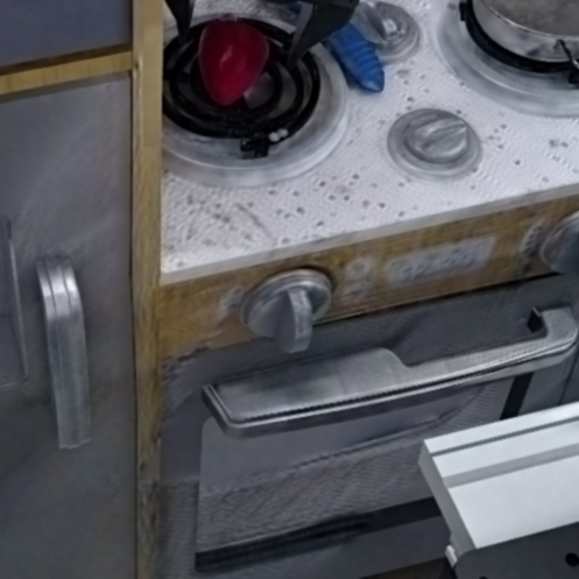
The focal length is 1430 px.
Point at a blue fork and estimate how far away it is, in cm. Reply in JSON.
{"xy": [367, 73], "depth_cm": 85.7}
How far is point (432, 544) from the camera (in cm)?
116.8
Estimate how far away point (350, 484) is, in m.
1.083
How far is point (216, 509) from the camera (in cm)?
105.7
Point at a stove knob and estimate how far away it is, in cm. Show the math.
Position in the image: (426, 132)
Endpoints: (404, 138), (466, 138)
Size in pixels = 466 - 404 = 62 px
Physical size ~ 3.6 cm
Depth = focal length * physical size / size in pixels = 1430 * 3.6 / 62 = 83.0 cm
